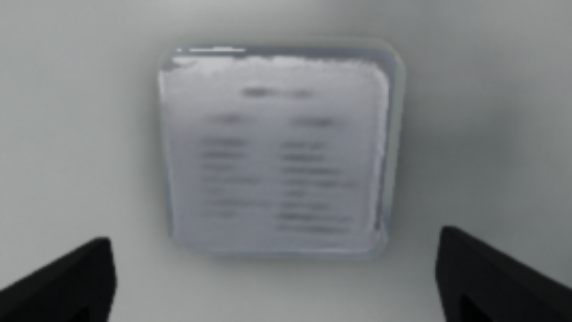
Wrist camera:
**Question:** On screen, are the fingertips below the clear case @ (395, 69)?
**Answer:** Yes.

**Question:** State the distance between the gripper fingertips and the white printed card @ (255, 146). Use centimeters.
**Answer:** Approx. 3.8 centimeters.

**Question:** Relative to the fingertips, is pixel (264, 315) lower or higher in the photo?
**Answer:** Lower.

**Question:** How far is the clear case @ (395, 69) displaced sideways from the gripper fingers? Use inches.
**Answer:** Right: 1.3 inches.

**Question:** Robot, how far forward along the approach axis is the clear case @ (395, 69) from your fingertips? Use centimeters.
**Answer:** Approx. 4.0 centimeters.

